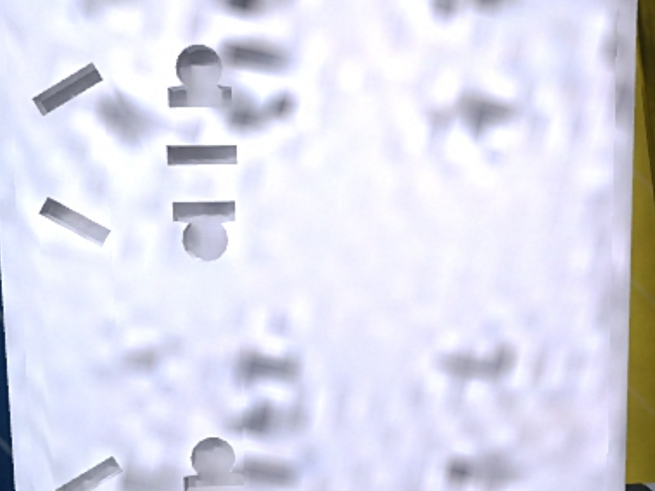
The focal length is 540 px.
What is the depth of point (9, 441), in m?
0.219
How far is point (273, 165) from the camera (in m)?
0.060
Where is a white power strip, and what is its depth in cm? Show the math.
Pixel: (341, 331)
Endpoints: (0, 256), (630, 225)
Apparent size = sqrt((630 - 0)**2 + (256 - 225)**2) = 631 px
True size ~ 7.2 cm
Depth = focal length * true size / apparent size = 540 * 7.2 / 631 = 6.2 cm
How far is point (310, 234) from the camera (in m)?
0.061
